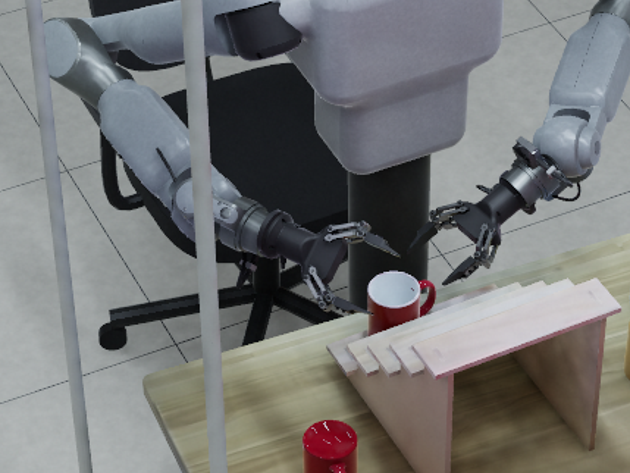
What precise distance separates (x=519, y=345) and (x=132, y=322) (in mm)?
1557

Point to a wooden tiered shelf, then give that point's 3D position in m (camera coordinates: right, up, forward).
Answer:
(557, 350), at (0.357, -0.168, 3.516)

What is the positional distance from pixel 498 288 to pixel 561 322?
0.406m

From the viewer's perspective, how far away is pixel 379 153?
11.782 feet

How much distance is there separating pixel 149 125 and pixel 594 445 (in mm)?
806

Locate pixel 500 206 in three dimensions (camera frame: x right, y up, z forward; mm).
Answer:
(279, 45, 3604)

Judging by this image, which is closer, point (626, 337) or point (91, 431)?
point (626, 337)

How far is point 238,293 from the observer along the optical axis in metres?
4.700

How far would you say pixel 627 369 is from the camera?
11.890ft

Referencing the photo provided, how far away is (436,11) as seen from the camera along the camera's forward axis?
3436 mm

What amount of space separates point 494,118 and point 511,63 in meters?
0.203

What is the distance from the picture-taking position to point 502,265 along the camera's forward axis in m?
4.934

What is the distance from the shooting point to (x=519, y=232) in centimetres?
500.9

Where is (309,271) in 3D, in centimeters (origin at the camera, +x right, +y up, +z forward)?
(-0.8, -4.8, 334.0)

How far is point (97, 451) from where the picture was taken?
455.6 centimetres

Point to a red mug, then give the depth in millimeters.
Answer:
[386, 309], 3557 millimeters

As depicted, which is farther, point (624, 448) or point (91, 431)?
point (91, 431)

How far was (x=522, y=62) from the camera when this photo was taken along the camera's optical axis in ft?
17.862
